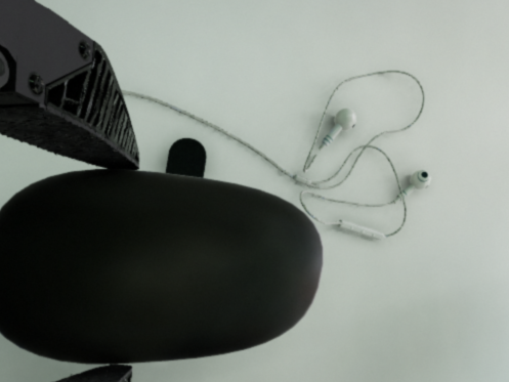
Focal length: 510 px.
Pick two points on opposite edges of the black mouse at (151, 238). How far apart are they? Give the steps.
Actual size ≈ 6.8 cm
Edges: (151, 171), (151, 362)
Size in pixels = 362 - 171 = 191 px
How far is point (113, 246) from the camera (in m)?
0.17
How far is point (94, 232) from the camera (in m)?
0.17
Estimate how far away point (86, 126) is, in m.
0.14
